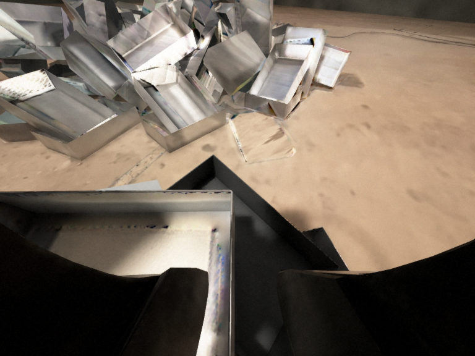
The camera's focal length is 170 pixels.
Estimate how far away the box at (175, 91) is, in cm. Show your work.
True size ≈ 13.9 cm
Edge pixels: (152, 110), (188, 81)
Size in the image = √((188 - 152)² + (110 - 81)²) = 46 px
Depth = focal length · true size / size in the image = 170 · 13.9 / 46 = 51.4 cm
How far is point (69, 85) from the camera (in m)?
0.45
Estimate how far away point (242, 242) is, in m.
0.23
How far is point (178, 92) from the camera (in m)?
0.53
